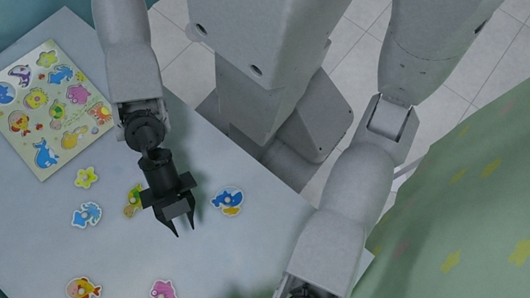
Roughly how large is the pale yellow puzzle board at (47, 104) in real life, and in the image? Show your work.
Physical size ≈ 22.5 cm
Edges: (6, 138), (84, 75)
Apparent size = √((84 − 6)² + (138 − 75)²) = 100 px
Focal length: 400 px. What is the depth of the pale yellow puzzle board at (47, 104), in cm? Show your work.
Distance from the camera = focal length × physical size / apparent size = 400 × 22.5 / 100 = 90.0 cm
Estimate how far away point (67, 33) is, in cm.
102.0
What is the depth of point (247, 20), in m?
0.551
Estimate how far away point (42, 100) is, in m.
0.947
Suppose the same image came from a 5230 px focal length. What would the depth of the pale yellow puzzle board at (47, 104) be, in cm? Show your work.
Distance from the camera = focal length × physical size / apparent size = 5230 × 22.5 / 100 = 1176.8 cm
